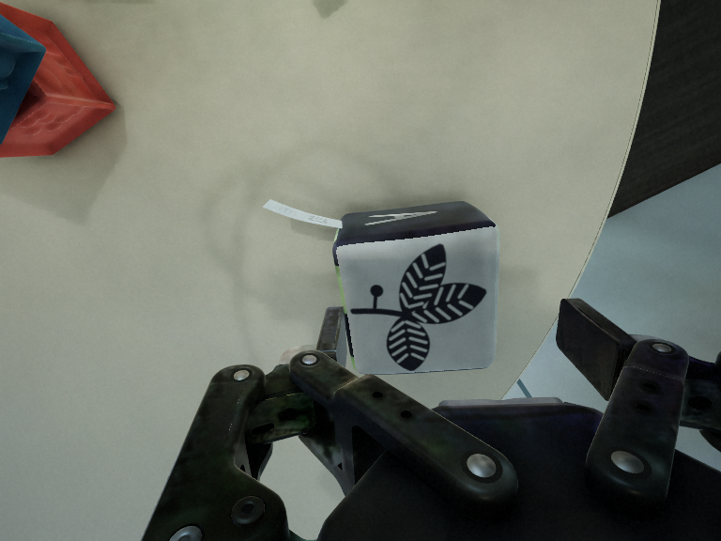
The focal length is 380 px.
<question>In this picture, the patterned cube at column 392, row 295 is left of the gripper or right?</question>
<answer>The answer is left.</answer>
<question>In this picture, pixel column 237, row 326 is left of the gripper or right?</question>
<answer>The answer is left.</answer>
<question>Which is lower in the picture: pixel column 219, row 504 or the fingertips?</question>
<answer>Pixel column 219, row 504 is lower in the picture.</answer>
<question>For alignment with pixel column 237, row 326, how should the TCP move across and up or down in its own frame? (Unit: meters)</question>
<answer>To line the gripper up with pixel column 237, row 326 in its own frame, it should move 0.131 meters to the left and 0.059 meters down.</answer>
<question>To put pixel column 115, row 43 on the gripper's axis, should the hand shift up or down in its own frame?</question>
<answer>In the end effector's frame, the vertical direction toward pixel column 115, row 43 is up.</answer>
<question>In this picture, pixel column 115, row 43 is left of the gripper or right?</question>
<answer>The answer is left.</answer>
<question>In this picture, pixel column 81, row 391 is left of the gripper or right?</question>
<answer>The answer is left.</answer>
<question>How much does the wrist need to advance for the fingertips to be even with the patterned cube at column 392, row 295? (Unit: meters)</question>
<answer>0.019 meters from the fingertips.</answer>
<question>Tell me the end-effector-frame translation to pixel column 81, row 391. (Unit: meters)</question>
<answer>The gripper should go 0.260 meters to the left, 0.115 meters down and 0.094 meters forward.</answer>
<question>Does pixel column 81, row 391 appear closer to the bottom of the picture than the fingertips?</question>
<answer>Yes.</answer>
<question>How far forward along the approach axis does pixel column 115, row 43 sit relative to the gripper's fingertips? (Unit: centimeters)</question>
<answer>Around 9.6 centimeters to go.</answer>
